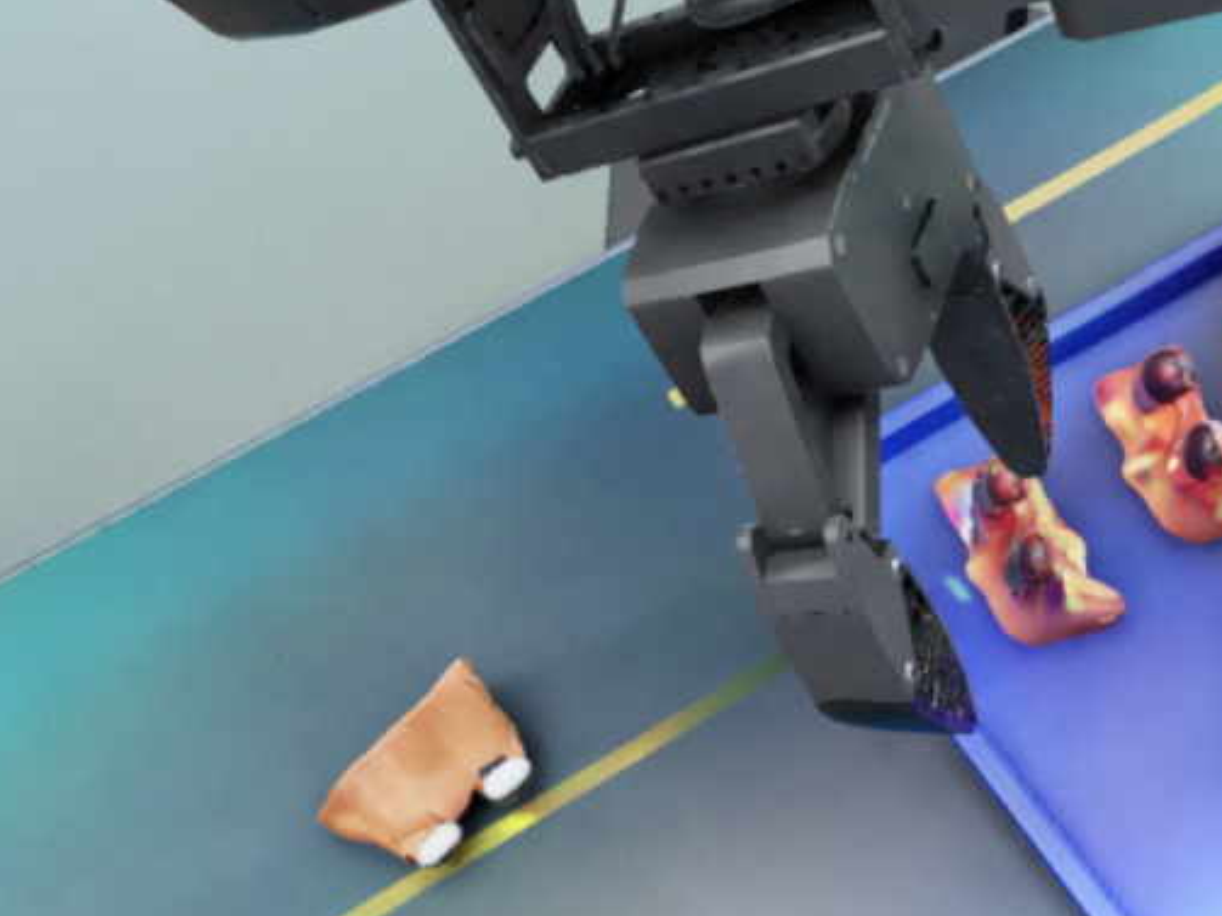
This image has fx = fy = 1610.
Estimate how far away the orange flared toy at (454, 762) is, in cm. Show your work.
Real span ≈ 6.2 cm
Endpoints: (376, 842), (502, 714)
Apparent span = sqrt((502 - 376)^2 + (842 - 714)^2) = 180 px
Depth = focal length * real span / apparent span = 1610 * 6.2 / 180 = 55.5 cm
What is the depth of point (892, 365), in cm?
35.3
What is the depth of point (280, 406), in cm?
160.8
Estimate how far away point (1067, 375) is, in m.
0.618
